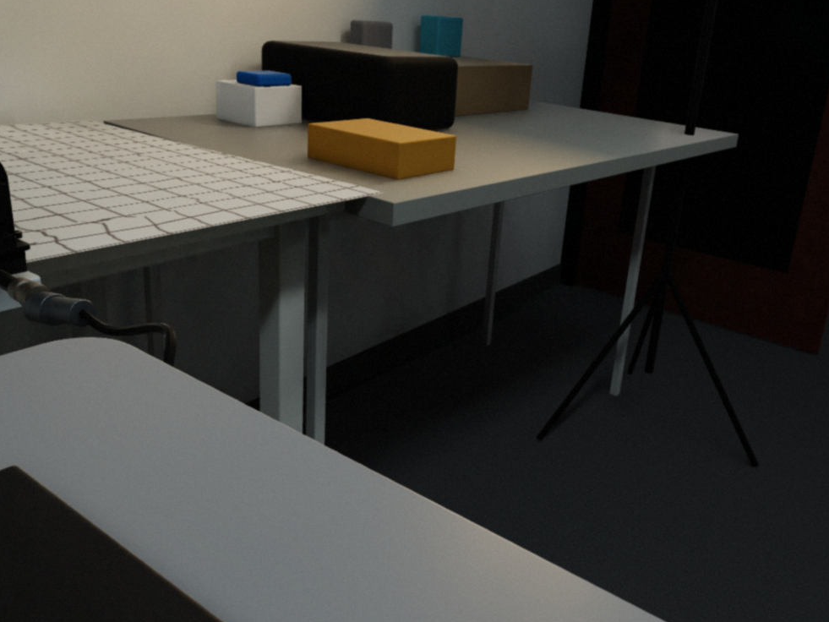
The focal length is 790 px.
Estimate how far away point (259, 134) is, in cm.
134.0
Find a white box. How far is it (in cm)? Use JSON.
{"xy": [265, 111], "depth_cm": 141.0}
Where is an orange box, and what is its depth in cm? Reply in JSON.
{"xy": [349, 147], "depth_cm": 112.6}
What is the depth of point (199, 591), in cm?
23.7
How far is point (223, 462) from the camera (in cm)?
30.2
